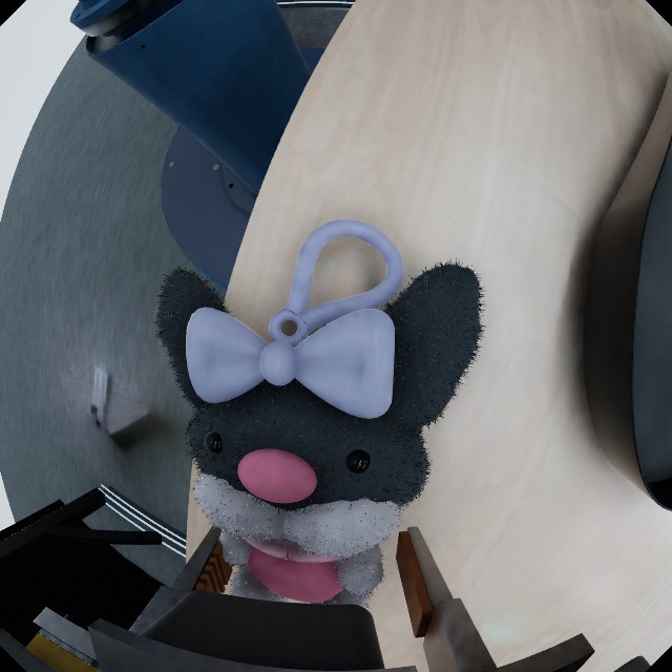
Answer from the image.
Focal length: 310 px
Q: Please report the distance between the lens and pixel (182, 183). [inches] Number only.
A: 20.2
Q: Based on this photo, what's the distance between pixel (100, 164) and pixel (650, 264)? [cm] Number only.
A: 148.5
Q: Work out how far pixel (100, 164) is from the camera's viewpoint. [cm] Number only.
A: 87.3
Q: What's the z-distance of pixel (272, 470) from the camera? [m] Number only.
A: 0.065
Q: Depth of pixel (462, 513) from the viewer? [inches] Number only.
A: 4.3
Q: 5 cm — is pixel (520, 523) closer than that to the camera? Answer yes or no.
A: no
